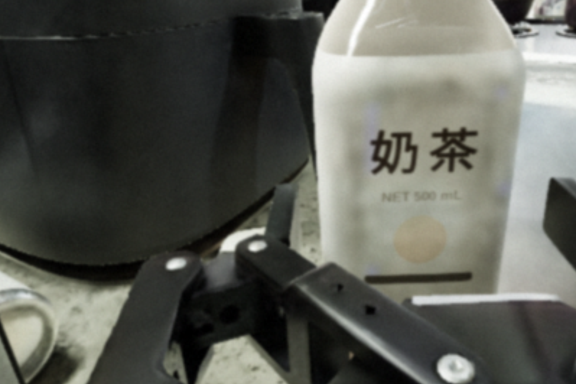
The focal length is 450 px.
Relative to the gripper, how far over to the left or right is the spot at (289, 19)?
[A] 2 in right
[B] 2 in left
B
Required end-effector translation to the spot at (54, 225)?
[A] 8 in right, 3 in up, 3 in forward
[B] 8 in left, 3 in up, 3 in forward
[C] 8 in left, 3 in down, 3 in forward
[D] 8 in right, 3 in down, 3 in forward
C
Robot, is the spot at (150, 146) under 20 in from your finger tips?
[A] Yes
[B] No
A
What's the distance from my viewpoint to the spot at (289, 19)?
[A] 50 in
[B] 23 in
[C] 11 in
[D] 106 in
C
